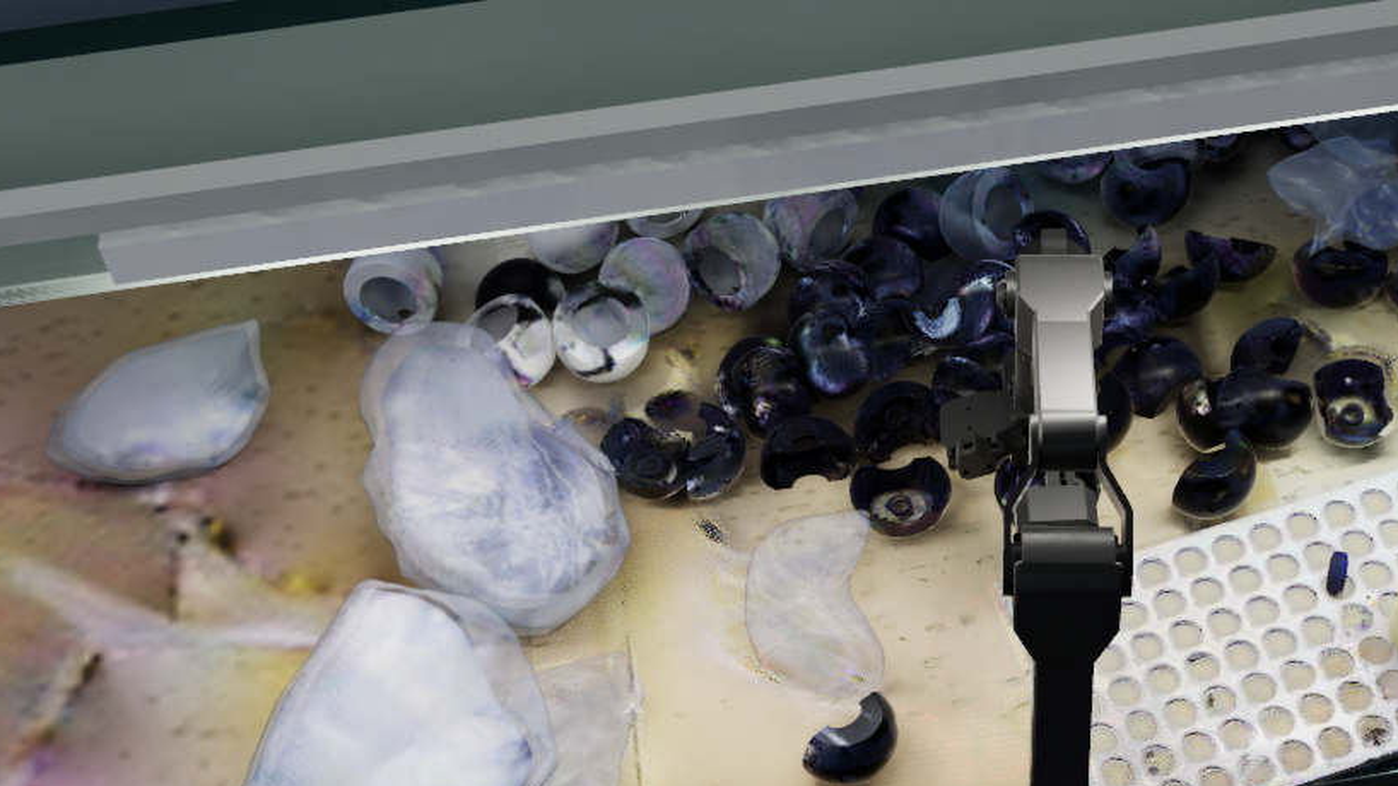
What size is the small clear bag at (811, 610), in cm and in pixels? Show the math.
Real span ≈ 14.6 cm
Endpoints: (801, 517), (820, 693)
Span in pixels = √((820 − 801)² + (693 − 517)²) = 177 px
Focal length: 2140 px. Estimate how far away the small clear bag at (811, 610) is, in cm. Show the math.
Distance from the camera = focal length × real span ÷ span in pixels = 2140 × 14.6 ÷ 177 = 176.5 cm
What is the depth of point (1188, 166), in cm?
201.2
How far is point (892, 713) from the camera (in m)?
1.666
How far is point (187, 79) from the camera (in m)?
1.532
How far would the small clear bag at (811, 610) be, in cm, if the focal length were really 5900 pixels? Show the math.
Distance from the camera = focal length × real span ÷ span in pixels = 5900 × 14.6 ÷ 177 = 486.7 cm
